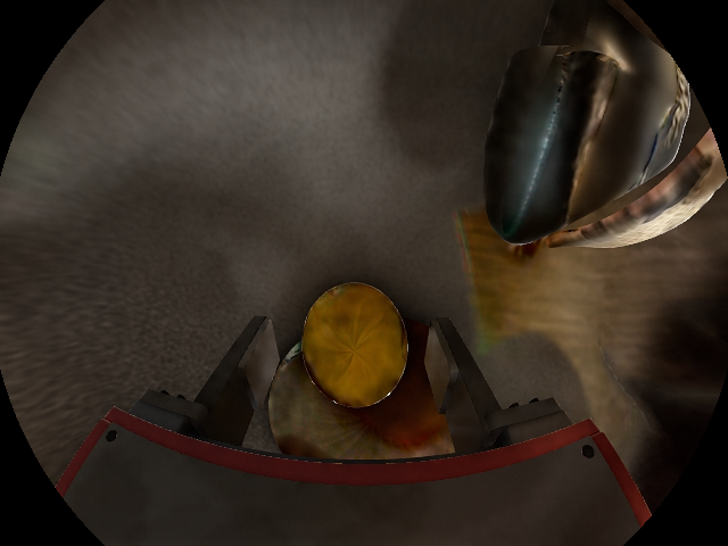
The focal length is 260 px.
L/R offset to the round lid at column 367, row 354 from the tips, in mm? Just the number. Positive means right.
+9
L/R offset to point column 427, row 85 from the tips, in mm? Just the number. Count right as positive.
+42
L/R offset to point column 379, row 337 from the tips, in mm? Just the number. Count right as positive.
+16
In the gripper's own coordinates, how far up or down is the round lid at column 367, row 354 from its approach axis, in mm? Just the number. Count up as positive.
-19
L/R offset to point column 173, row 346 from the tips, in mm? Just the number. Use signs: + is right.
-123
